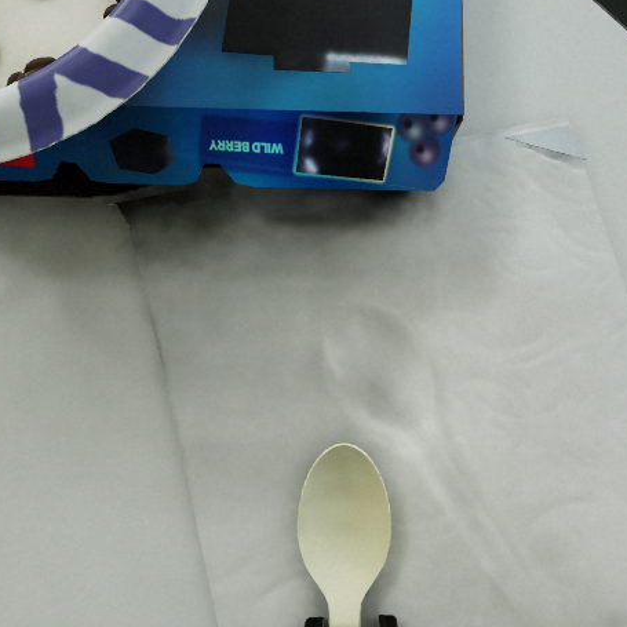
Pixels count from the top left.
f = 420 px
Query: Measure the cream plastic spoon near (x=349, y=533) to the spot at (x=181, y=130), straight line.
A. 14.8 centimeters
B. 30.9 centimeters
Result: A.
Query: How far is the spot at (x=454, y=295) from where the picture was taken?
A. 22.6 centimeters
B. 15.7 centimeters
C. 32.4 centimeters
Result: B.
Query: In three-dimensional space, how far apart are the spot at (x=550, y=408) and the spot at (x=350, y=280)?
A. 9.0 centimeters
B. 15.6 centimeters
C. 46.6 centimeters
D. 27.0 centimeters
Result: A.
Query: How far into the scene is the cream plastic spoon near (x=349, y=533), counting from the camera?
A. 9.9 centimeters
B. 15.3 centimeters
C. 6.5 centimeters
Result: B.
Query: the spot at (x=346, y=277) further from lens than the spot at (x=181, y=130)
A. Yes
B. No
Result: A.
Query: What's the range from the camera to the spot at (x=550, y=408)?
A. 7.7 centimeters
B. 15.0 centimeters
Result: B.
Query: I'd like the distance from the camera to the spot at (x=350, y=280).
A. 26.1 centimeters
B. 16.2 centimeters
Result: B.
